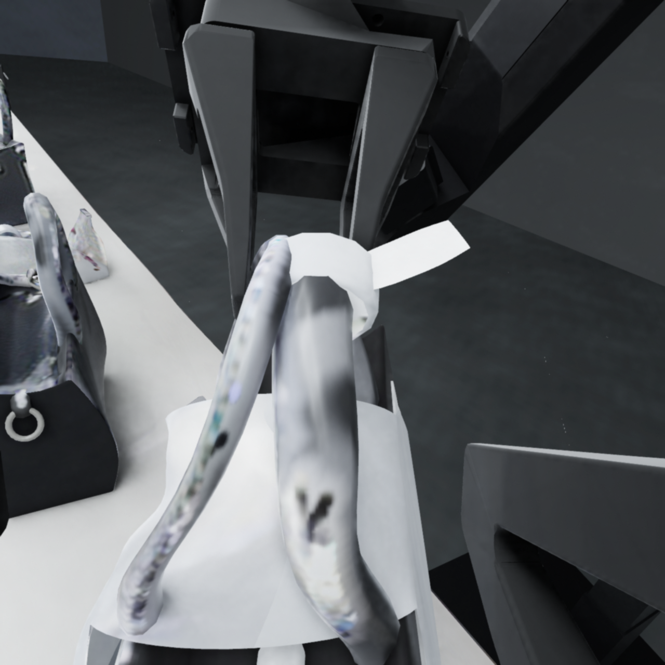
Operator: Point (343, 520) vs point (196, 390), which is nearer the lens?
Robot: point (343, 520)
Operator: distance camera point (268, 640)
Robot: about 114 mm
Operator: How far into the scene is point (142, 291), counting from the camera?
Robot: about 723 mm
